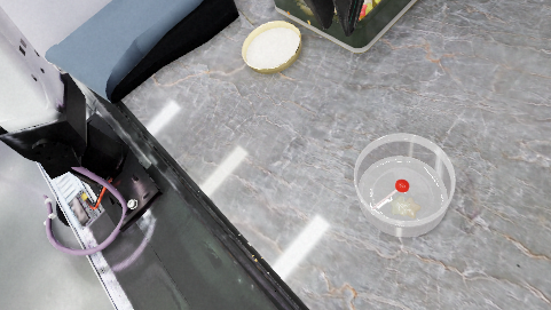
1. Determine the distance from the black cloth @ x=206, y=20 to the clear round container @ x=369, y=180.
About 35.1cm, straight-line.
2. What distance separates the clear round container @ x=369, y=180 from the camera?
About 35.9cm from the camera.
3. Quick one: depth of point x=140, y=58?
I'd estimate 53.2cm.
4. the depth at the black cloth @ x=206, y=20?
I'd estimate 51.5cm.
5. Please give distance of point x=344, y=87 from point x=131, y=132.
Somewhere around 31.6cm.
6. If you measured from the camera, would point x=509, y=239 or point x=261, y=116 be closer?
Point x=509, y=239 is closest.
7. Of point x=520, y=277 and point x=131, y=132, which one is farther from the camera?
The farther one is point x=131, y=132.
